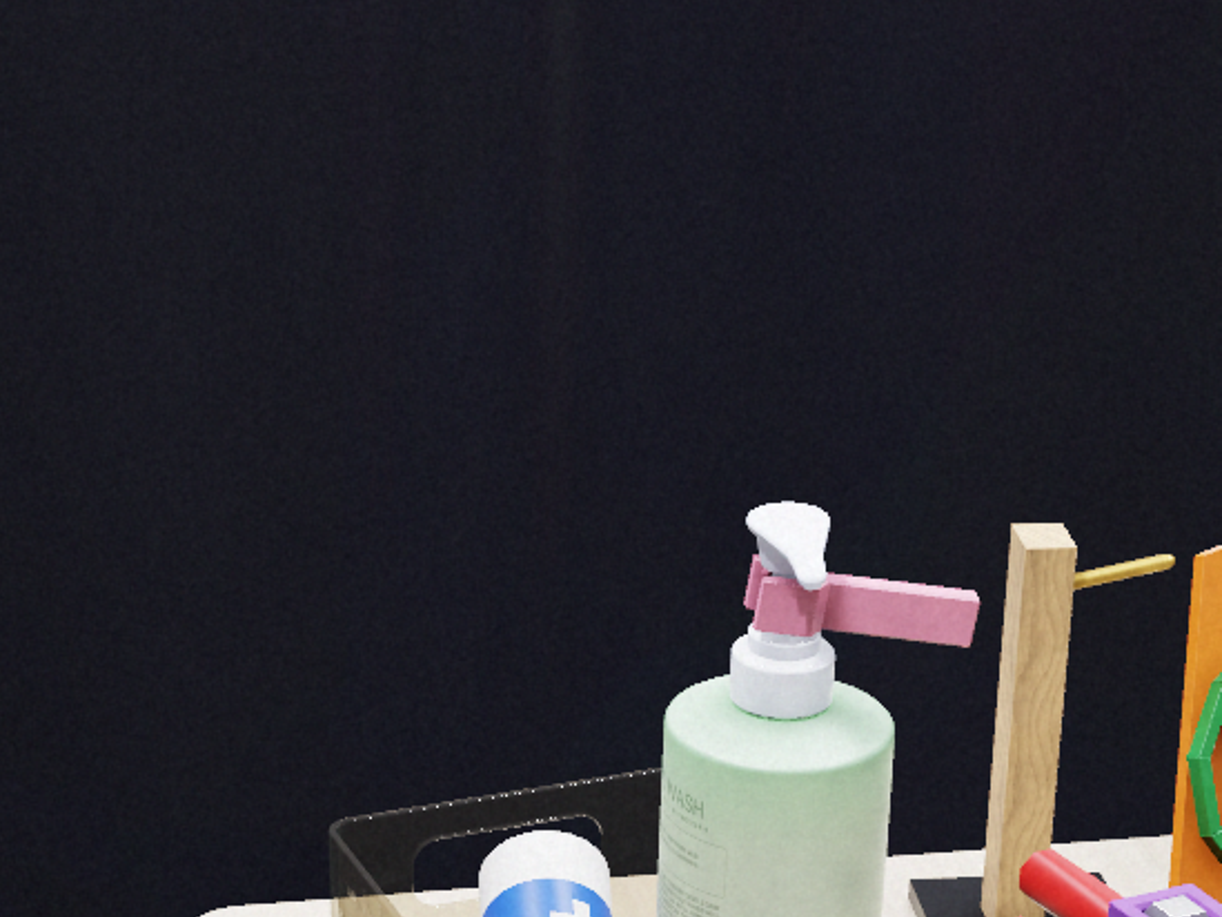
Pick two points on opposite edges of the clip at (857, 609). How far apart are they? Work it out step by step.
Real span ~ 7.8 cm
Edges: (745, 591), (974, 629)
Span in the image = sqrt((974 - 745)**2 + (629 - 591)**2) = 232 px
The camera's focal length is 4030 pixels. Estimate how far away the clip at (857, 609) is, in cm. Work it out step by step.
Depth = focal length * real span / span in the image = 4030 * 7.8 / 232 = 135.5 cm
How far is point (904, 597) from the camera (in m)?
1.346
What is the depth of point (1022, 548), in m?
1.534
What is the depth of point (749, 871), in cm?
134.7
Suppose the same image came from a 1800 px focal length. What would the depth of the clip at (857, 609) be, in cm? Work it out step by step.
Depth = focal length * real span / span in the image = 1800 * 7.8 / 232 = 60.5 cm
